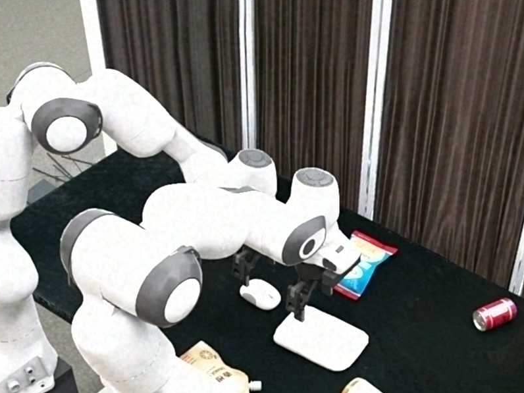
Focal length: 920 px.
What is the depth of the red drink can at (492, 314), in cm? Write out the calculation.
True size: about 10.0 cm
Edge pixels: (474, 323), (514, 305)
Apparent size = sqrt((514 - 474)^2 + (323 - 305)^2) = 44 px
Depth = focal length * true size / apparent size = 920 * 10.0 / 44 = 209.1 cm
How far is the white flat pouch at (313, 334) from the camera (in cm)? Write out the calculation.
True size: about 19.2 cm
Edge pixels: (284, 319), (357, 356)
Apparent size = sqrt((357 - 284)^2 + (356 - 319)^2) = 82 px
Depth = focal length * true size / apparent size = 920 * 19.2 / 82 = 215.4 cm
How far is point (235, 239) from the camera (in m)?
1.382
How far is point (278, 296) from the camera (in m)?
2.160
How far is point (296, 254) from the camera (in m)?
1.587
